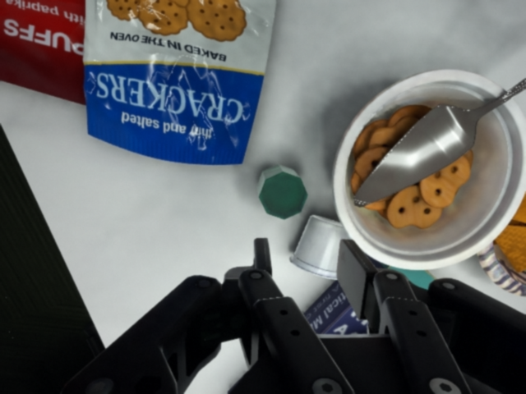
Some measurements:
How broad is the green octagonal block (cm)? 3.7
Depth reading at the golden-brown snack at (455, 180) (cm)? 29.1
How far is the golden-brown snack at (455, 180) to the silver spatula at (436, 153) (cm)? 3.7
